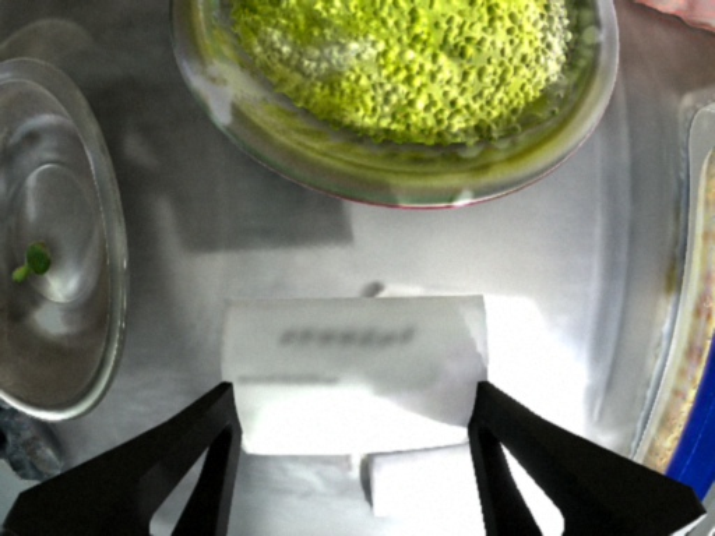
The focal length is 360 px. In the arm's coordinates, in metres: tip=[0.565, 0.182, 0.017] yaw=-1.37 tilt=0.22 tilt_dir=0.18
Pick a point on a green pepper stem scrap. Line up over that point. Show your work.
Green pepper stem scrap: pixel (38, 264)
Where the gripper would land: (353, 319)
Error right in the picture: about -0.180 m
Error up in the picture: about 0.032 m
Picture right, in the arm's axes = (cos(yaw), sin(yaw)) = (cos(-1.37), sin(-1.37)) = (0.199, -0.980)
Picture up, in the arm's axes = (-sin(yaw), cos(yaw)) = (0.980, 0.199)
Move = error right * picture right + error up * picture up = -0.180 * (0.199, -0.980) + 0.032 * (0.980, 0.199) = (-0.004, 0.183) m
Target = tip + move = (0.565, 0.182) + (-0.004, 0.183) = (0.561, 0.365) m
Distance to move = sqrt((-0.004)^2 + 0.183^2) = 0.183 m
Lined up before the move (within 0.02 m)? 0.183 >= 0.02, so no
